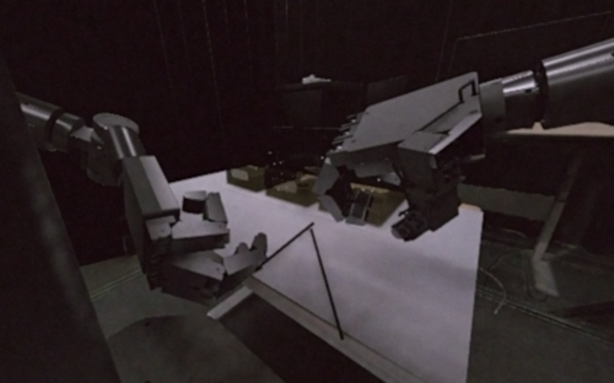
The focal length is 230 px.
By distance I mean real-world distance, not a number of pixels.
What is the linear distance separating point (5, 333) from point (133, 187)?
13.1cm

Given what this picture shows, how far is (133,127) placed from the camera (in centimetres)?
36.0

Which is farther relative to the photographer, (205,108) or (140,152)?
(205,108)

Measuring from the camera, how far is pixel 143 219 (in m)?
0.19

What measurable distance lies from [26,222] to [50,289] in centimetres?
4.9

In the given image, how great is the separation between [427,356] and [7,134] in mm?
364

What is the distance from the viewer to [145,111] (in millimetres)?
1312

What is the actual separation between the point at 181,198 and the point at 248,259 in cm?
47.3

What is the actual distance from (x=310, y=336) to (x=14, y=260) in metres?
1.01

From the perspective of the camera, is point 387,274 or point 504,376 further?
point 504,376

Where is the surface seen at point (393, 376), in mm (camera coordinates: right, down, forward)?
(80, 181, 235)

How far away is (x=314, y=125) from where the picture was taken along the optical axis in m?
1.71

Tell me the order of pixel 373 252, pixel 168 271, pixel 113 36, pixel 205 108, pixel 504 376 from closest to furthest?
pixel 168 271, pixel 373 252, pixel 504 376, pixel 113 36, pixel 205 108

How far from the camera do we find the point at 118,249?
4.432 feet

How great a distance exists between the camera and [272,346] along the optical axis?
883mm

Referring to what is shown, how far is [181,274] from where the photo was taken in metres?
0.21

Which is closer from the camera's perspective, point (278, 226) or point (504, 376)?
point (278, 226)

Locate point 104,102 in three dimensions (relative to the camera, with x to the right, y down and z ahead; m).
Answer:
(-1.136, -0.494, 1.145)

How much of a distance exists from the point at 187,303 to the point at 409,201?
1210mm

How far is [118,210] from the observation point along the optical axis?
50.67 inches

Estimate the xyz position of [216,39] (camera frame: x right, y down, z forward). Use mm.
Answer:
(-690, -1112, 1650)

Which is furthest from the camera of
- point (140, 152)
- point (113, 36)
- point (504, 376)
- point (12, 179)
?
point (113, 36)

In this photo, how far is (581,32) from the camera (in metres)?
1.24
